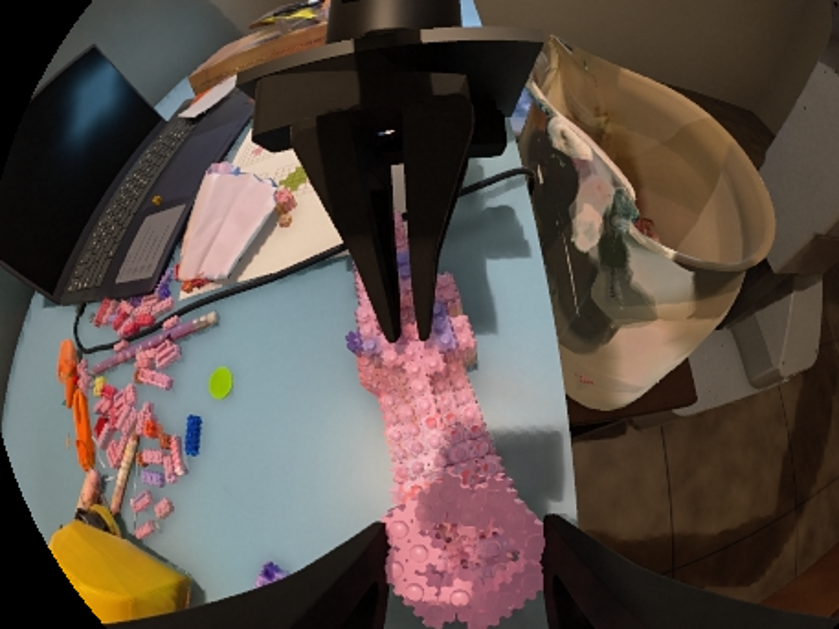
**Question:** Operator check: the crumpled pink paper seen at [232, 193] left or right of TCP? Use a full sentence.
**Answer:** In this image, the crumpled pink paper seen at [232, 193] sits on the gripper's left.

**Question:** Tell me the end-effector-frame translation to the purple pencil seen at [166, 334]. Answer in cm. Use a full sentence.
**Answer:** In the gripper's frame, the offset from the fingertips to the purple pencil seen at [166, 334] is 20.3 centimeters left, 2.8 centimeters up and 9.6 centimeters forward.

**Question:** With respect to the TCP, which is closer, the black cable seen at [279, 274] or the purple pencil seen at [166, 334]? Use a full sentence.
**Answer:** Of the purple pencil seen at [166, 334] and the black cable seen at [279, 274], the fingertips are closer to the black cable.

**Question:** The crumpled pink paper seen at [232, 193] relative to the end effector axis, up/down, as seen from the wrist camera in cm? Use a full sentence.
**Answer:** Viewed through the wrist-mounted camera, the crumpled pink paper seen at [232, 193] is displaced vertically from the gripper's boresight by 13.0 centimeters up.

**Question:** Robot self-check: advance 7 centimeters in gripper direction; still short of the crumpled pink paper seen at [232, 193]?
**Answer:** yes

